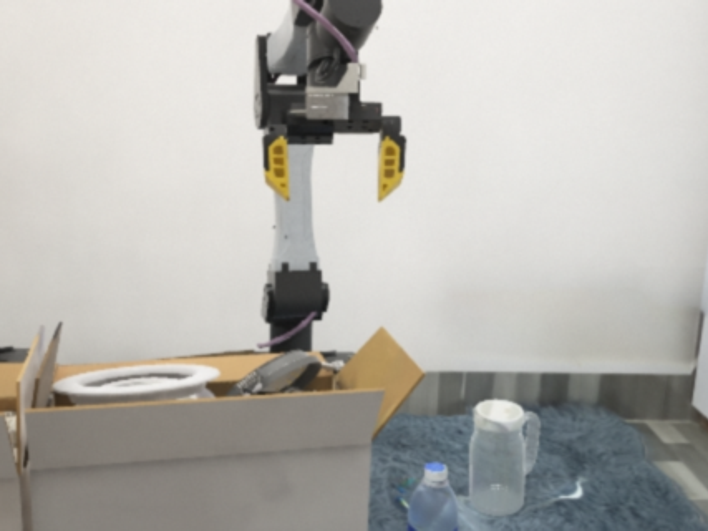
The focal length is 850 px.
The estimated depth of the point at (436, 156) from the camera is 1.60 metres.
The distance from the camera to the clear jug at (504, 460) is 1.32 metres.
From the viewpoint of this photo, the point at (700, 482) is 1.50 metres away.
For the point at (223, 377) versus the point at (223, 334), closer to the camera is the point at (223, 377).
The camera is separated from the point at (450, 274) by 1.66 metres.
